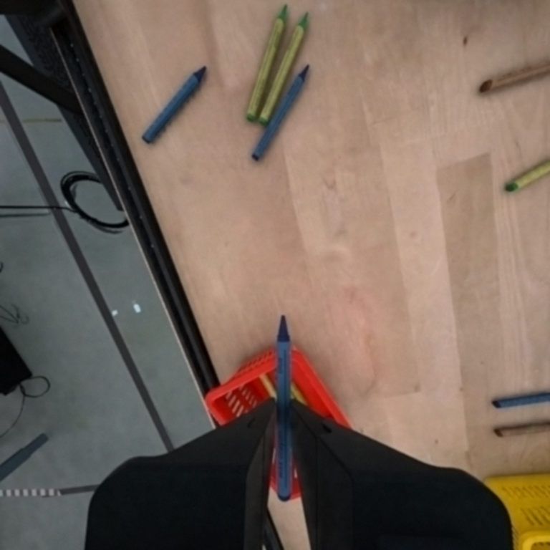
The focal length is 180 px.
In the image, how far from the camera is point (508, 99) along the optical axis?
162mm

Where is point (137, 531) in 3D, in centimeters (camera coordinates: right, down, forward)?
(-2.5, 4.7, 3.3)

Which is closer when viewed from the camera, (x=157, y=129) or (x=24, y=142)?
(x=157, y=129)

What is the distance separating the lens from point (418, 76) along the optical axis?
0.163m

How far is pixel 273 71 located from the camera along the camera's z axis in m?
0.170

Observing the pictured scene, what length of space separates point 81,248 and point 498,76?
5.582 feet

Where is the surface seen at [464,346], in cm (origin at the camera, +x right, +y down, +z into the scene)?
(22.3, 8.4, 21.1)

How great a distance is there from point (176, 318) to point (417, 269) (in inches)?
11.13

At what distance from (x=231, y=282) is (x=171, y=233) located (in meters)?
0.089

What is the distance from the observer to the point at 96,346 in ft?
4.129

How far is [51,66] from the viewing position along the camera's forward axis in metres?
0.429

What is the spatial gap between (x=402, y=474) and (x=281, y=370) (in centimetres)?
6.5

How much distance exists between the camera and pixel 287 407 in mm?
94

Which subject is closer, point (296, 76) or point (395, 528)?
point (395, 528)

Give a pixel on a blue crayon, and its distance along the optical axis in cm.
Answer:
[283,393], 9.4 cm

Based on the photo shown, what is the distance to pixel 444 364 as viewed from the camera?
21.8 centimetres

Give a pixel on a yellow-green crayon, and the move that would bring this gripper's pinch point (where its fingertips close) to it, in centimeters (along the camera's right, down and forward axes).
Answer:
[545, 167], offset (24.3, -17.3, 6.4)

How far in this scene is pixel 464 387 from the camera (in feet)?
0.728

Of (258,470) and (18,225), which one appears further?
(18,225)

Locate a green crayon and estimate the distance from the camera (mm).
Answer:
(285, 69), 162 mm
